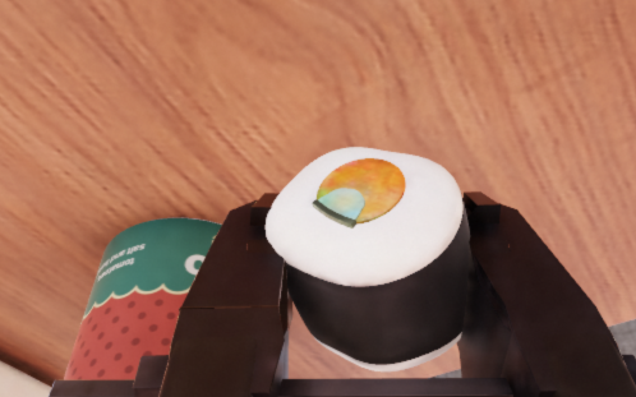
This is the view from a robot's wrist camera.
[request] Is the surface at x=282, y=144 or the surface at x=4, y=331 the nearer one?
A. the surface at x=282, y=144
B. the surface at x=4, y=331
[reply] A
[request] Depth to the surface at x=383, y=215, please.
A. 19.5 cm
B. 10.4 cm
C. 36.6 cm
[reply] B
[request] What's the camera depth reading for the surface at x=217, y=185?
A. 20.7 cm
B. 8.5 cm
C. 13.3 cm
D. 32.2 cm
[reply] A
